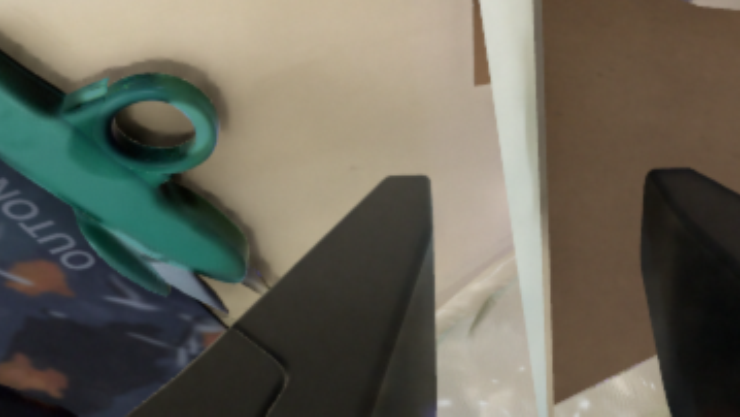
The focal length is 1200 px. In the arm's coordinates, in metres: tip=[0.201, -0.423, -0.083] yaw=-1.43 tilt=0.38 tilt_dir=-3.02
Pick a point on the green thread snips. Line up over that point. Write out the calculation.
Green thread snips: at (172, 244)
Spot straight below the gripper: (526, 125)
Error right in the image ≈ -0.078 m
Error up in the image ≈ -0.173 m
Image right, in the arm's axes = (cos(yaw), sin(yaw)) = (cos(-1.43), sin(-1.43)) = (0.140, -0.990)
Image up, in the arm's axes = (-sin(yaw), cos(yaw)) = (0.990, 0.140)
Move = error right × image right + error up × image up = -0.078 × (0.140, -0.990) + (-0.173) × (0.990, 0.140) = (-0.182, 0.053) m
New position = tip + move = (0.201, -0.423) + (-0.182, 0.053) = (0.019, -0.370) m
Length of the move = √((-0.182)² + 0.053²) = 0.190 m
Lined up to begin with (within 0.02 m)? 0.190 ≥ 0.02, so no
